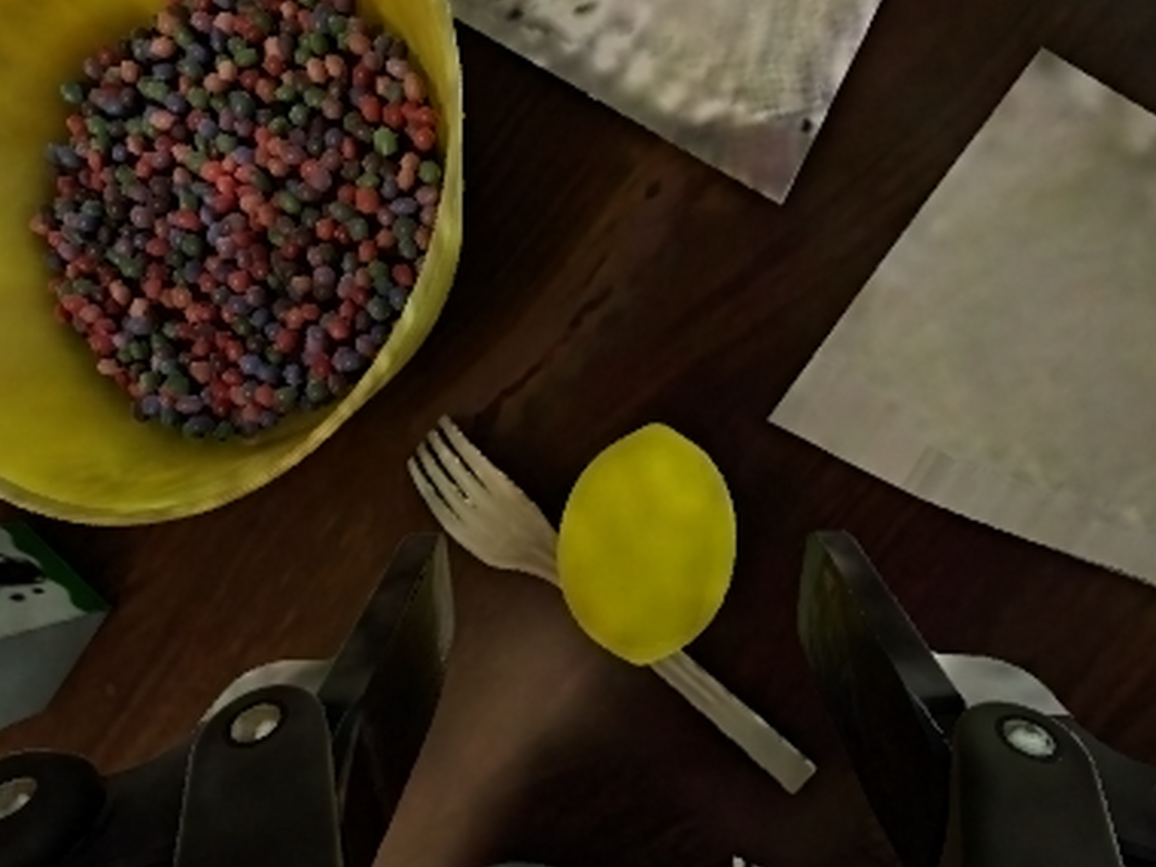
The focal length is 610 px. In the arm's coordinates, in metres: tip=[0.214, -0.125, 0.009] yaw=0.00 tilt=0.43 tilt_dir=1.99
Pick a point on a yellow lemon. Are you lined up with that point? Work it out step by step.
Yellow lemon: at (643, 546)
Where the gripper would land: (647, 538)
Error right in the image: about -0.001 m
Error up in the image: about -0.002 m
Image right, in the arm's axes = (cos(yaw), sin(yaw)) = (cos(0.00), sin(0.00)) = (1.000, 0.000)
Image up, in the arm's axes = (-sin(yaw), cos(yaw)) = (0.000, 1.000)
Move = error right * image right + error up * image up = -0.001 * (1.000, 0.000) + (-0.002) * (0.000, 1.000) = (-0.001, -0.002) m
Goal = tip + move = (0.214, -0.125) + (-0.001, -0.002) = (0.213, -0.127) m
Distance to move = sqrt((-0.001)^2 + (-0.002)^2) = 0.002 m
Lined up (within 0.02 m)? 0.002 < 0.02, so yes
